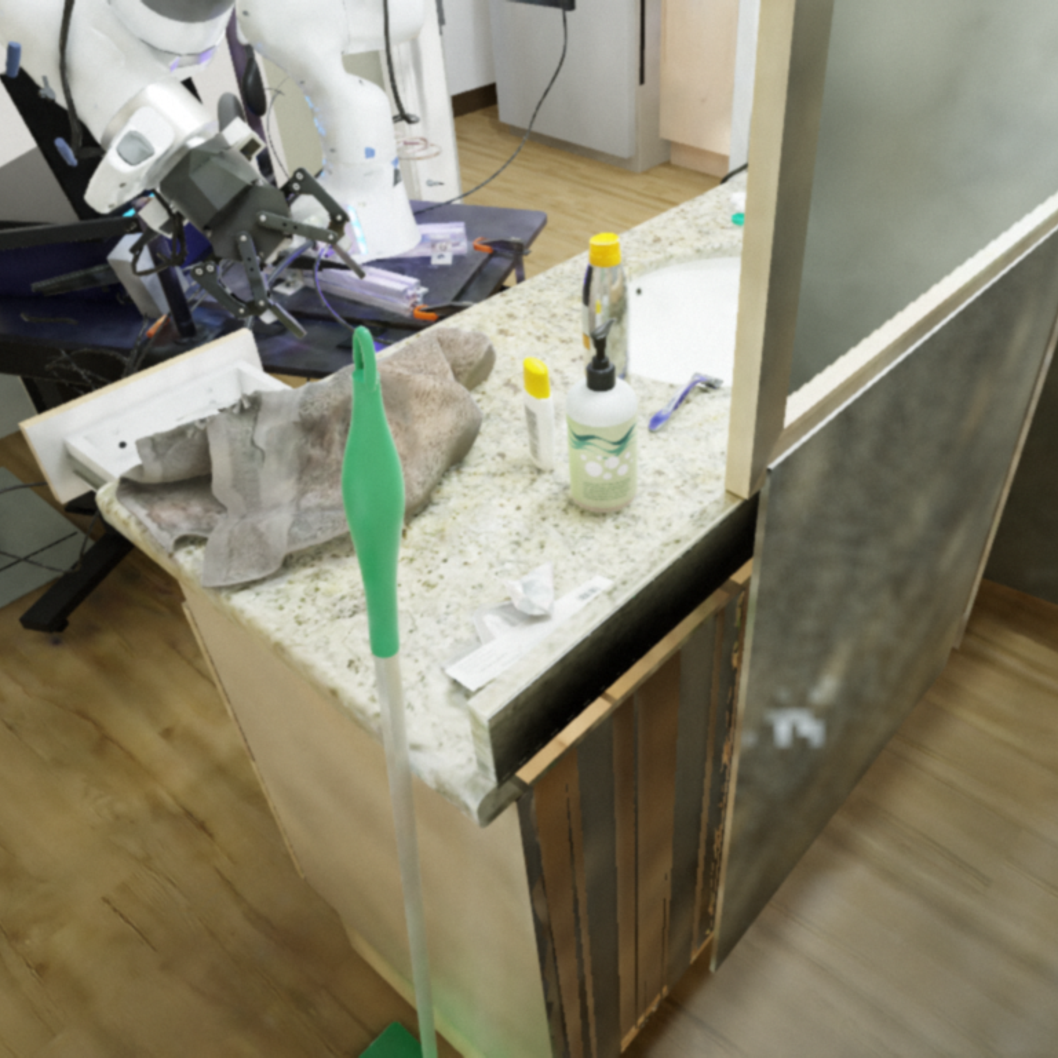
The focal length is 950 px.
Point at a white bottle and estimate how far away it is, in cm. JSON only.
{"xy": [544, 420], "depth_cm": 93.9}
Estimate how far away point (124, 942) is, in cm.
146.0
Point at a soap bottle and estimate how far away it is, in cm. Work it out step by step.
Position in the image: (593, 433)
Edges: (567, 444), (637, 444)
Span in pixels = 637 - 567 = 70 px
Actual span ≈ 6.6 cm
Distance from the camera = focal length · actual span / span in pixels = 950 · 6.6 / 70 = 89.6 cm
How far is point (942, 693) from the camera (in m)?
1.844
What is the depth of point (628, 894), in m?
1.027
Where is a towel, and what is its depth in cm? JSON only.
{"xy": [216, 482], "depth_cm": 91.5}
